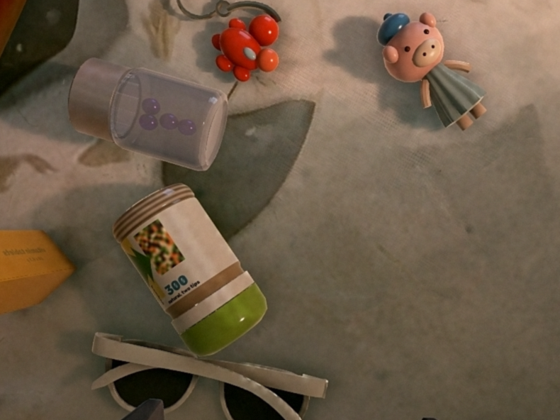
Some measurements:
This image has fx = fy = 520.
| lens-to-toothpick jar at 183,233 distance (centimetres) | 23.6 |
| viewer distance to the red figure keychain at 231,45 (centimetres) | 26.3 |
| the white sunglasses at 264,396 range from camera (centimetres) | 24.7 |
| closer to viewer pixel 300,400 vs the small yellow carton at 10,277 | small yellow carton at 10,277 |
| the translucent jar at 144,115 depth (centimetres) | 23.8 |
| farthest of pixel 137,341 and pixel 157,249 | pixel 137,341 |
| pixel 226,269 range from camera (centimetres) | 23.9 |
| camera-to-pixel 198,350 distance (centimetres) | 23.6 |
